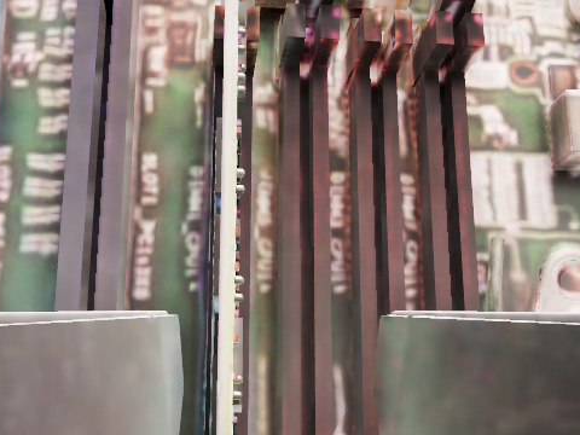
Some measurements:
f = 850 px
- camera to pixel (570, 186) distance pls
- The depth at pixel (570, 186) is 128 mm.
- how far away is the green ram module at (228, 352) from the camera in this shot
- The z-distance from the camera to the green ram module at (228, 352) is 82 mm.
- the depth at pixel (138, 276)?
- Pixel (138, 276) sits 117 mm from the camera.
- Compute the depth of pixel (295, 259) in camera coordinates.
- Pixel (295, 259) appears at a camera distance of 114 mm.
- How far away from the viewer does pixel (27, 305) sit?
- The depth of pixel (27, 305) is 115 mm.
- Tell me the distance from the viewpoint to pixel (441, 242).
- Pixel (441, 242) sits 117 mm from the camera.
